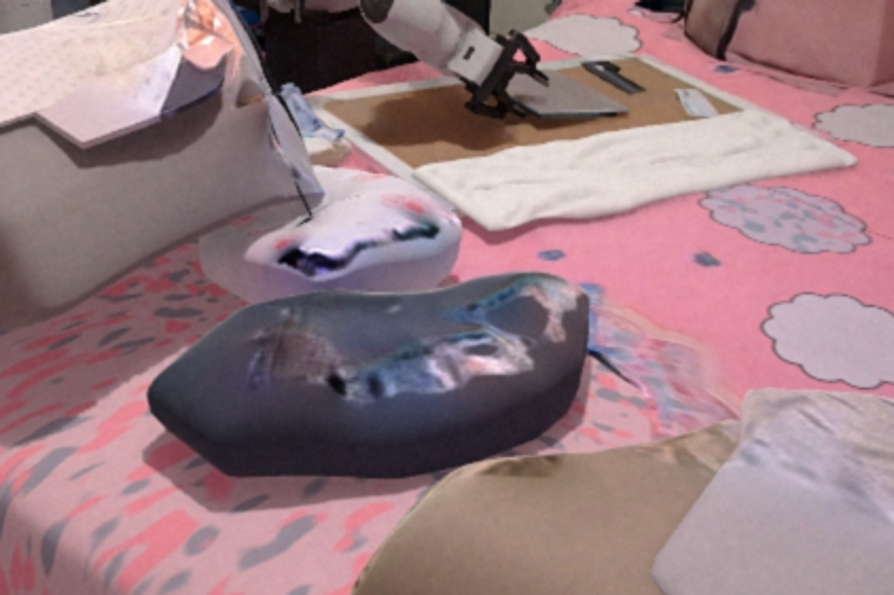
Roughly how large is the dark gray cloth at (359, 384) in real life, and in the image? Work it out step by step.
Physical size ≈ 42.6 cm
Opposite edges: (148, 404), (584, 363)
Size in the image = √((584 − 148)² + (404 − 363)²) = 438 px
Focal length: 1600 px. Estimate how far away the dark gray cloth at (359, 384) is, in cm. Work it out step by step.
Depth = focal length × physical size / size in the image = 1600 × 42.6 / 438 = 155.6 cm
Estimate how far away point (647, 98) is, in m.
2.495
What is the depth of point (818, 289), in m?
1.881
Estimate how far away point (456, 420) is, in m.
1.505
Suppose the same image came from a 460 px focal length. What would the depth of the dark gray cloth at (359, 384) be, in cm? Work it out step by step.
Depth = focal length × physical size / size in the image = 460 × 42.6 / 438 = 44.7 cm
